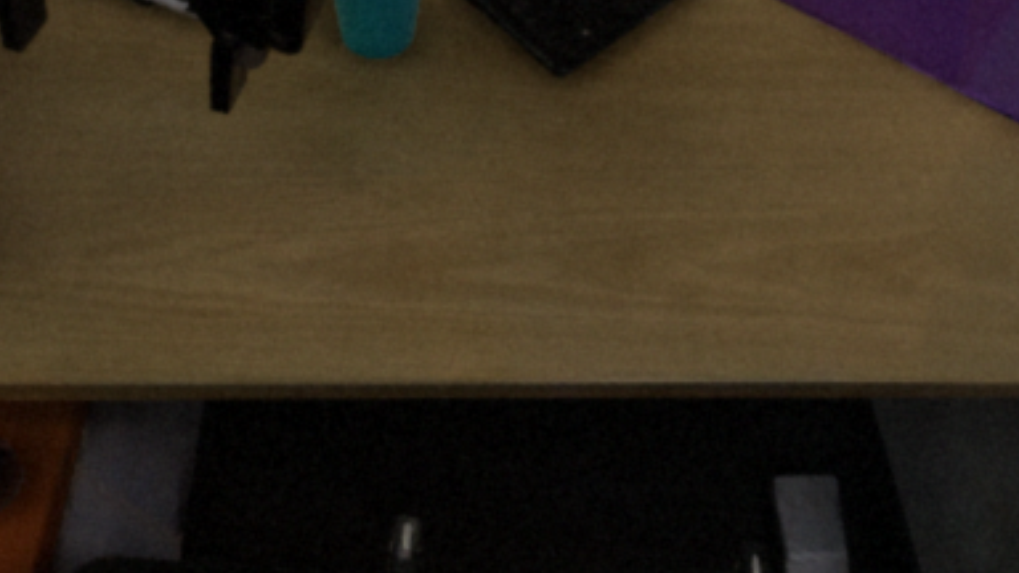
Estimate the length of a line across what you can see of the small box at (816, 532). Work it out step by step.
True span ≈ 9.4 cm
Opposite edges: (775, 538), (843, 529)
Apparent span = √((843 − 775)² + (538 − 529)²) = 69 px
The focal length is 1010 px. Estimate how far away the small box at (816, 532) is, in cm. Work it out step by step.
Depth = focal length × true span ÷ apparent span = 1010 × 9.4 ÷ 69 = 137.6 cm
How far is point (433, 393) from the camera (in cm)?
70.7
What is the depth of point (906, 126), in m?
0.854
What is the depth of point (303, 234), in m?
0.754
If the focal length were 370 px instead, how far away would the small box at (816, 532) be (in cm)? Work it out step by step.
Depth = focal length × true span ÷ apparent span = 370 × 9.4 ÷ 69 = 50.4 cm
